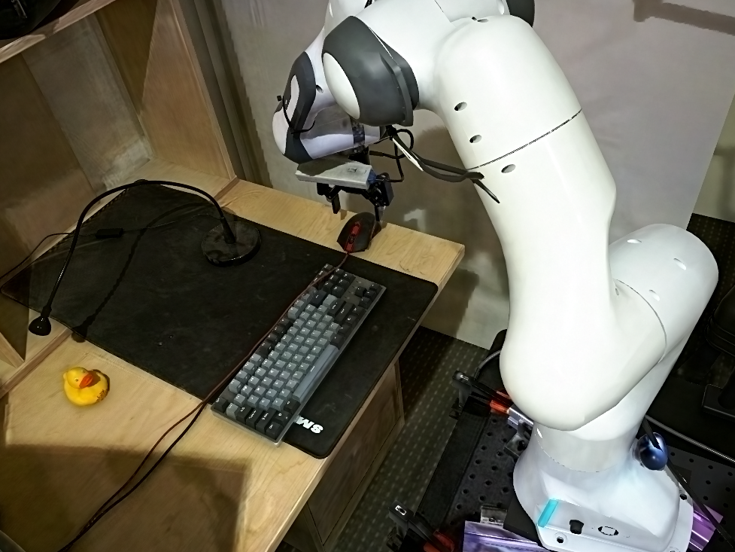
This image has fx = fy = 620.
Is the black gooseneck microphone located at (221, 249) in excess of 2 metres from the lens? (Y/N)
N
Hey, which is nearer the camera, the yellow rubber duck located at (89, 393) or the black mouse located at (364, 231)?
the yellow rubber duck
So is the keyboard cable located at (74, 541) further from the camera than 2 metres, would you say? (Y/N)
N
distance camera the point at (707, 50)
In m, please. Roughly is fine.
Looks like 1.1 metres.
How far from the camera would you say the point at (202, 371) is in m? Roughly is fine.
Its depth is about 1.1 metres.
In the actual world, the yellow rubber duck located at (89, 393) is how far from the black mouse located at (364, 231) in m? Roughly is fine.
The distance is about 0.6 metres.
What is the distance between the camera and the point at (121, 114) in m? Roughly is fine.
That's 1.5 metres.
